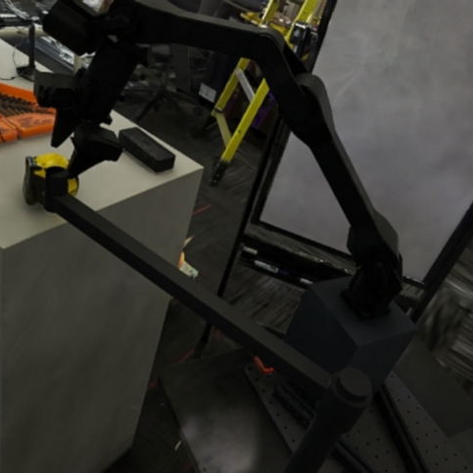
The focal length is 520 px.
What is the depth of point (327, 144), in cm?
71.9
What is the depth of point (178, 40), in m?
0.692
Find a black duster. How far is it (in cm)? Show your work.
Pixel: (134, 145)
Opposite edges: (119, 130), (172, 168)
Size in the image = sqrt((172 - 119)^2 + (168 - 130)^2) = 65 px
Actual size: about 13.1 cm
Depth = focal length * actual size / size in the image = 520 * 13.1 / 65 = 104.8 cm
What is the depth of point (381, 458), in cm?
87.8
